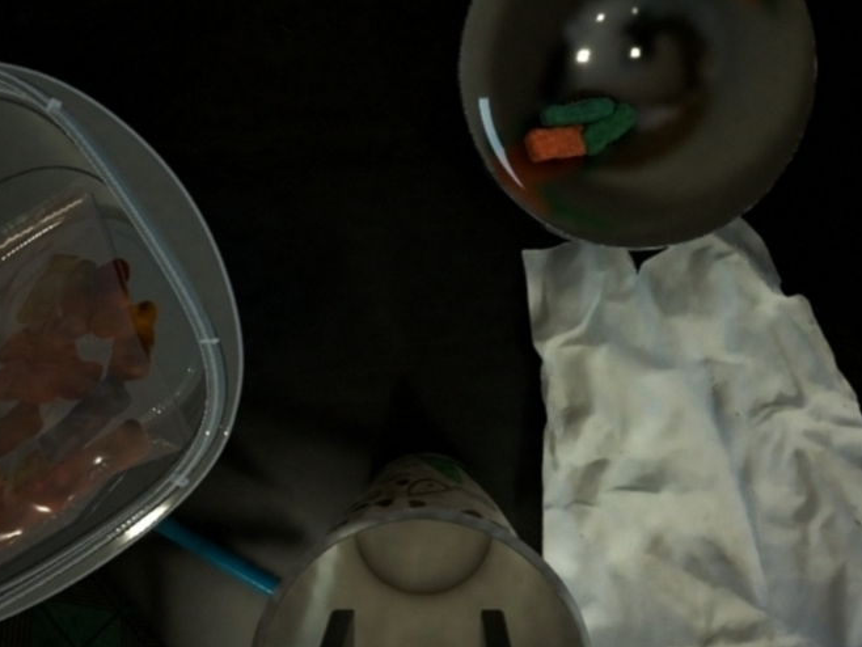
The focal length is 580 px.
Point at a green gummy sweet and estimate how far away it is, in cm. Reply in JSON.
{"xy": [598, 132], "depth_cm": 25.0}
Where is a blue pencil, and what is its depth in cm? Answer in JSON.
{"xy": [263, 583], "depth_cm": 25.6}
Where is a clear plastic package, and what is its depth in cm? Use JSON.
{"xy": [11, 398], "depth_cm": 18.8}
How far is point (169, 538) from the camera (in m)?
0.263
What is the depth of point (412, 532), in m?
0.253
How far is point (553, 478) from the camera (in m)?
0.247
